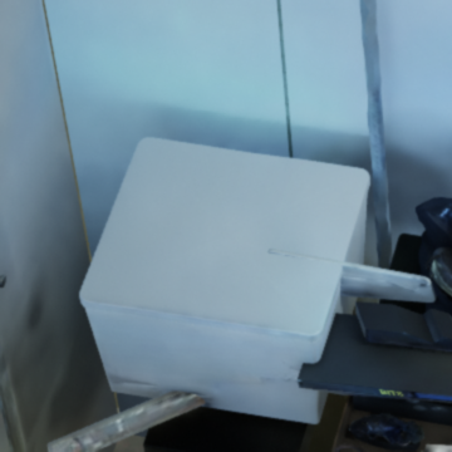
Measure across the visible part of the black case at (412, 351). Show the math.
Real size ≈ 17.4 cm
Edges: (401, 417), (419, 314)
Size in the image = √((419 - 401)² + (417 - 314)²) = 105 px
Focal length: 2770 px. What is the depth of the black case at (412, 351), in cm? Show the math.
Depth = focal length × real size / size in the image = 2770 × 17.4 / 105 = 459.0 cm
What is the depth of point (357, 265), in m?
4.499
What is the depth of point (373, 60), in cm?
441.4
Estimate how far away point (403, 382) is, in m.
4.430
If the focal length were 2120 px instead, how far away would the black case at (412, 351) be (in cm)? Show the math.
Depth = focal length × real size / size in the image = 2120 × 17.4 / 105 = 351.3 cm
